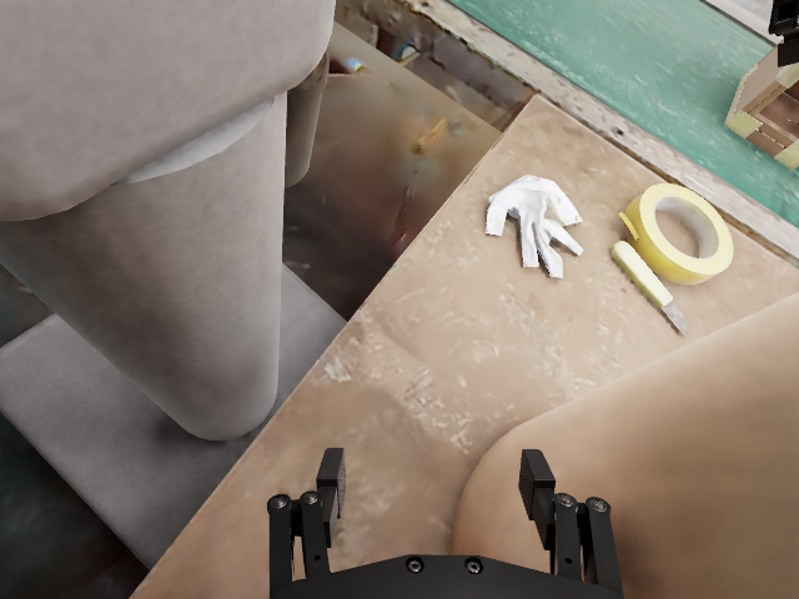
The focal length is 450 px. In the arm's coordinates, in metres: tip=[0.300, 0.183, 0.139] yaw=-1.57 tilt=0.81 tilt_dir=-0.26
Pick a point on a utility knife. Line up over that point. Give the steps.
Utility knife: at (661, 292)
Going straight down, the gripper lands at: (364, 487)
Gap right in the picture ≈ 0.284 m
Gap up in the picture ≈ 0.181 m
Picture right, in the arm's axes = (cos(yaw), sin(yaw)) = (cos(-1.57), sin(-1.57)) = (0.001, -1.000)
Picture up, in the arm's axes = (-sin(yaw), cos(yaw)) = (1.000, 0.001)
Move = gap right · picture right + gap up · picture up = 0.284 · (0.001, -1.000) + 0.181 · (1.000, 0.001) = (0.181, -0.284) m
Goal = tip + move = (0.300, 0.183) + (0.181, -0.284) = (0.481, -0.101) m
Length of the move = √(0.181² + (-0.284)²) = 0.337 m
Already lined up (within 0.02 m)? 0.337 ≥ 0.02, so no
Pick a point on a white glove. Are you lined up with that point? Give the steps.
White glove: at (547, 216)
Going straight down, the gripper lands at: (364, 487)
Gap right in the picture ≈ 0.167 m
Gap up in the picture ≈ 0.245 m
Picture right, in the arm's axes = (cos(yaw), sin(yaw)) = (cos(-1.57), sin(-1.57)) = (0.001, -1.000)
Picture up, in the arm's axes = (-sin(yaw), cos(yaw)) = (1.000, 0.001)
Move = gap right · picture right + gap up · picture up = 0.167 · (0.001, -1.000) + 0.245 · (1.000, 0.001) = (0.245, -0.167) m
Goal = tip + move = (0.300, 0.183) + (0.245, -0.167) = (0.545, 0.016) m
Length of the move = √(0.245² + (-0.167)²) = 0.297 m
Lined up (within 0.02 m)? 0.297 ≥ 0.02, so no
